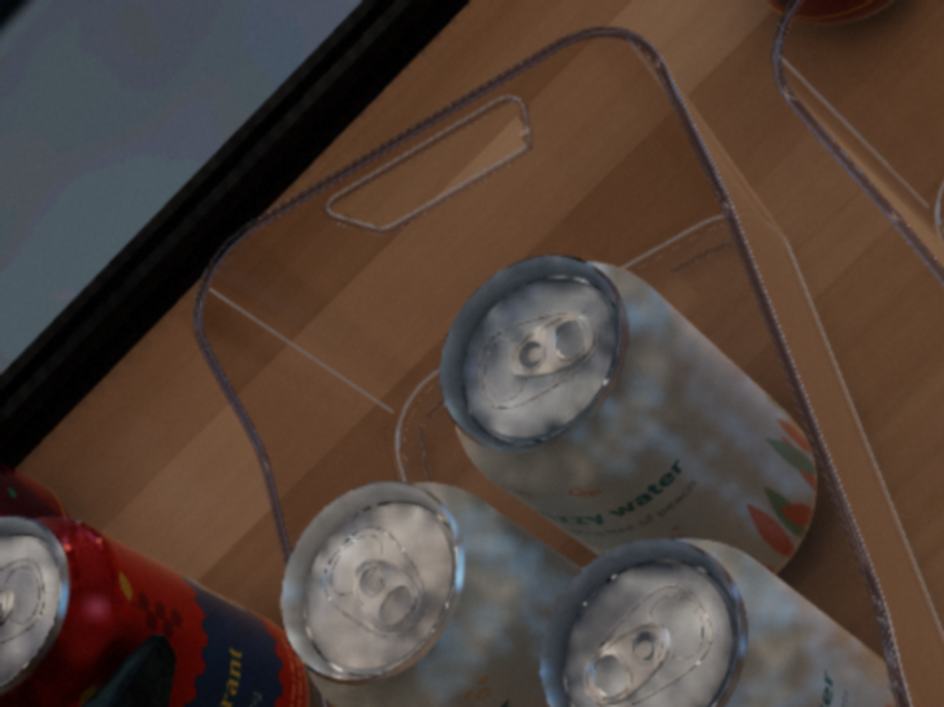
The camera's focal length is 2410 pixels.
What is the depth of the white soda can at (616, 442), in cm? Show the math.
Real size ≈ 6.4 cm
Opposite edges: (546, 518), (709, 342)
Size in the image = √((709 − 546)² + (518 − 342)²) = 240 px
Depth = focal length × real size ÷ size in the image = 2410 × 6.4 ÷ 240 = 64.3 cm
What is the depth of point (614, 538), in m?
0.647
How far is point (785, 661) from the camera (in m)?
0.567
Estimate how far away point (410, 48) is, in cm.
84.2
